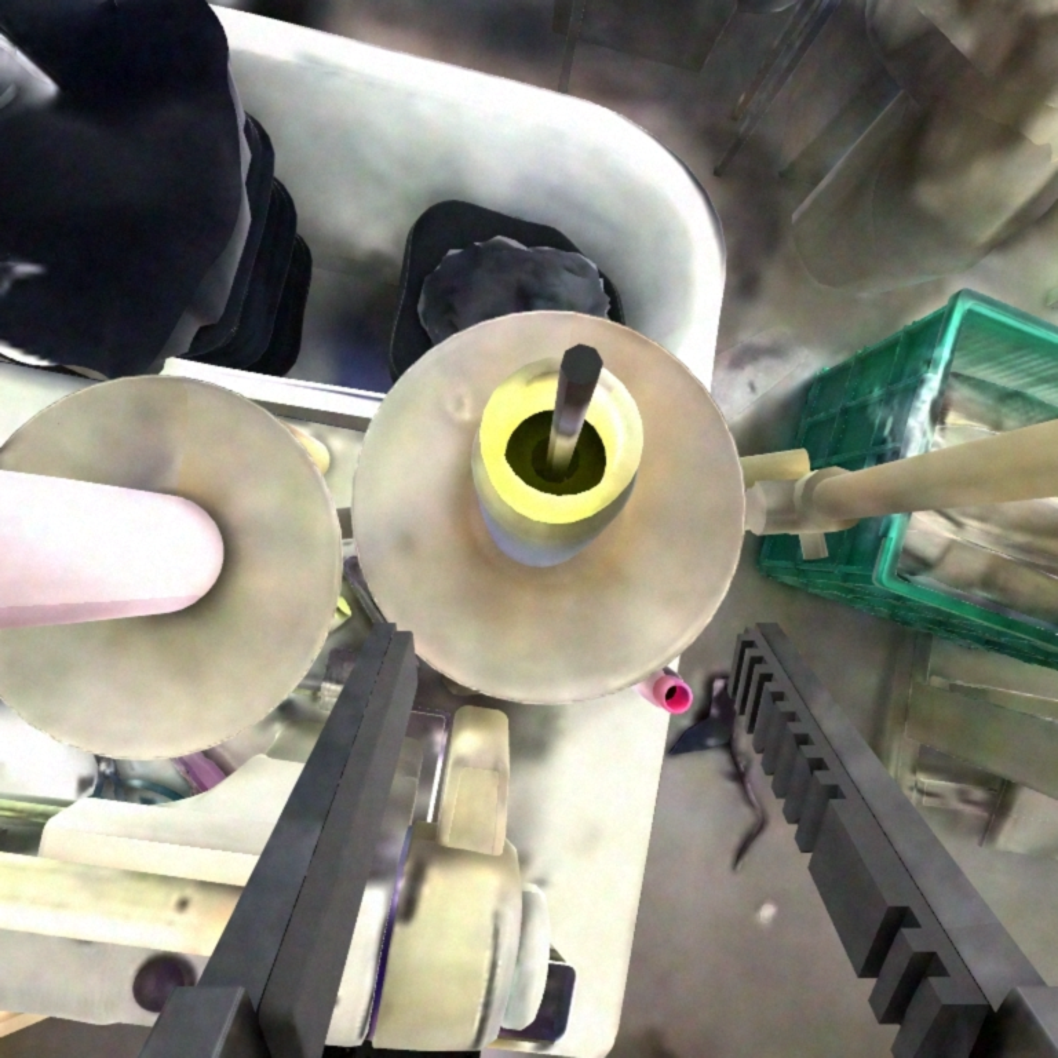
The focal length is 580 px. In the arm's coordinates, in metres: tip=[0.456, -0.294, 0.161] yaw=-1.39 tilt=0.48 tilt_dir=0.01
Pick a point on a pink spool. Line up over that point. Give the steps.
Pink spool: at (179, 547)
Going straight down, the gripper lands at: (524, 600)
Gap right in the image ≈ -0.108 m
Gap up in the image ≈ 0.019 m
Image right, in the arm's axes = (cos(yaw), sin(yaw)) = (cos(-1.39), sin(-1.39)) = (0.180, -0.984)
Image up, in the arm's axes = (-sin(yaw), cos(yaw)) = (0.984, 0.180)
Move = gap right × image right + gap up × image up = -0.108 × (0.180, -0.984) + 0.019 × (0.984, 0.180) = (-0.001, 0.110) m
Target = tip + move = (0.456, -0.294) + (-0.001, 0.110) = (0.455, -0.184) m
Distance to move = √((-0.001)² + 0.110²) = 0.110 m
Lined up before the move (within 0.02 m)? 0.110 ≥ 0.02, so no
